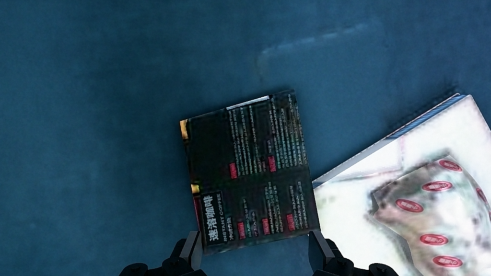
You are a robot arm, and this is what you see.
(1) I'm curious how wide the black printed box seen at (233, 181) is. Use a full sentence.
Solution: A gripper closing on the black printed box seen at (233, 181) needs an opening of about 0.116 m.
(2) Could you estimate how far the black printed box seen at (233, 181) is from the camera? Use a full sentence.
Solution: The black printed box seen at (233, 181) has a depth from the camera of 0.303 m.
